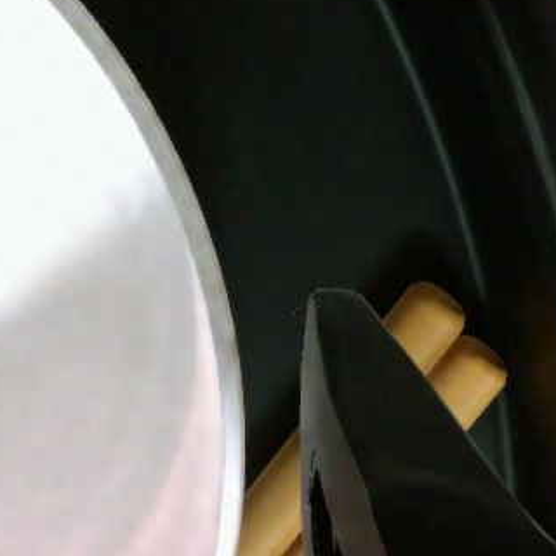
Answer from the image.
**Is the pointing axis of your fingers within 3.7 centimeters of point (296, 25)?**
Yes.

**What's the left-right separation from the fingertips to point (84, 77)?**
0.7 centimeters to the left.

**Fingertips to point (148, 112), what's the distance?**
2.1 centimeters.

**If the hand keeps moving straight where it points, how far until the fingertips are level with point (84, 77)?**
5.8 centimeters.

**Distance the end effector must still advance to draw level with point (296, 25)?**
6.1 centimeters.

